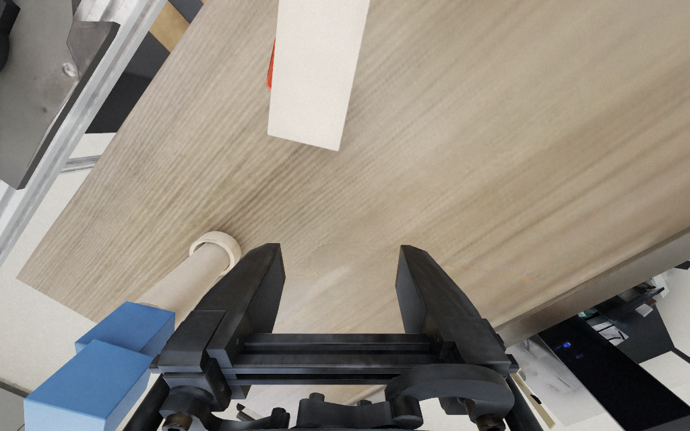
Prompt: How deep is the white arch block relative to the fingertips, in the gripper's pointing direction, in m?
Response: 0.015

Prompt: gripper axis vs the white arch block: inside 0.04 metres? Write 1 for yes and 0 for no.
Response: 0

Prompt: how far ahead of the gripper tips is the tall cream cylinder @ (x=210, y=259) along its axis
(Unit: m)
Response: 0.070

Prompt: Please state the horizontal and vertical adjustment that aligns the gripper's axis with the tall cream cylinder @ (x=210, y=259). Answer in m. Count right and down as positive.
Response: [-0.114, 0.054]

